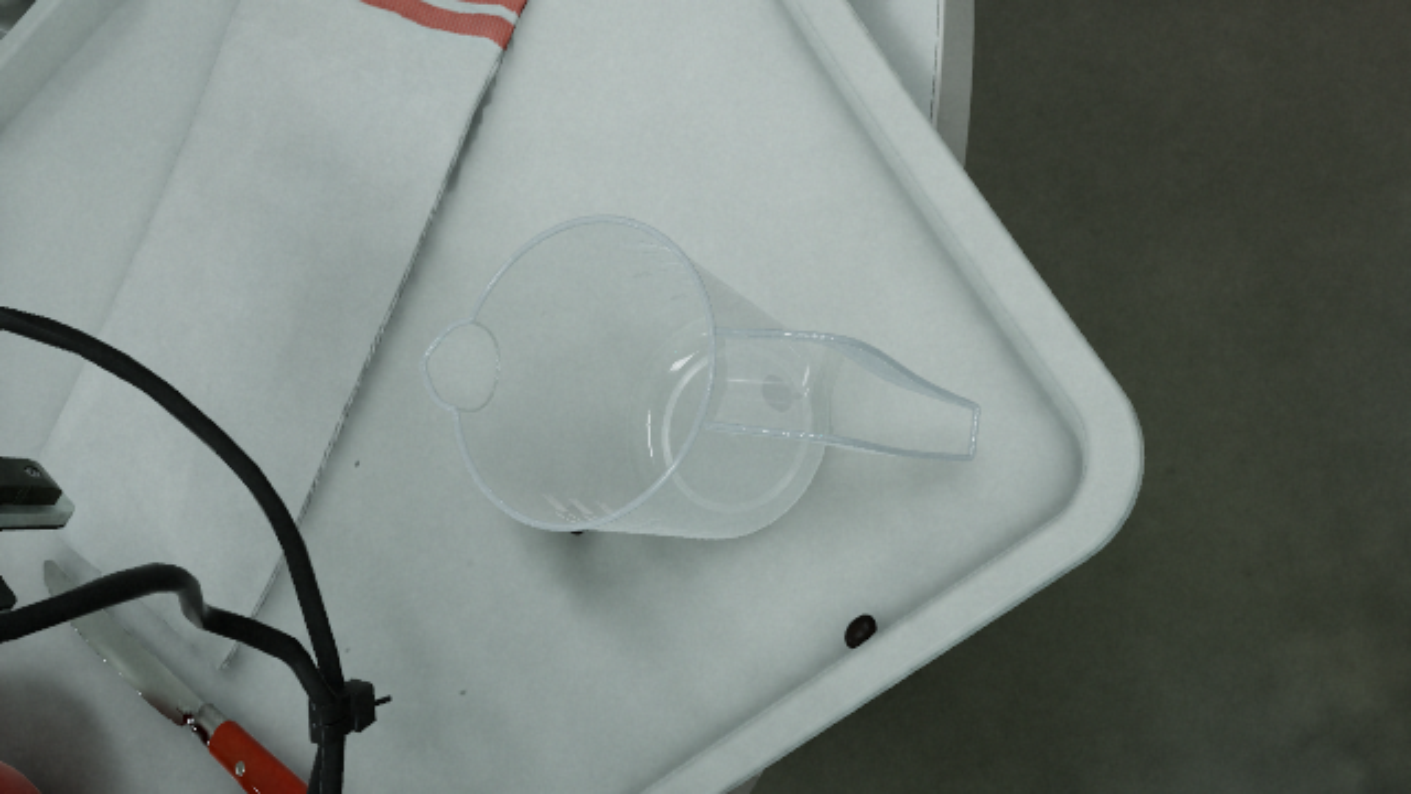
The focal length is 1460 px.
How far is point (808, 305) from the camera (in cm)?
43.9
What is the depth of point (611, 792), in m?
0.440
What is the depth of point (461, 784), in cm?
46.8
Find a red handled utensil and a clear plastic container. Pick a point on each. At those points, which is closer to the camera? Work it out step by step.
Red handled utensil: pixel (230, 735), depth ~ 51.1 cm
Clear plastic container: pixel (558, 382), depth ~ 42.6 cm
Compare the depths: 42.6 < 51.1
Closer: clear plastic container
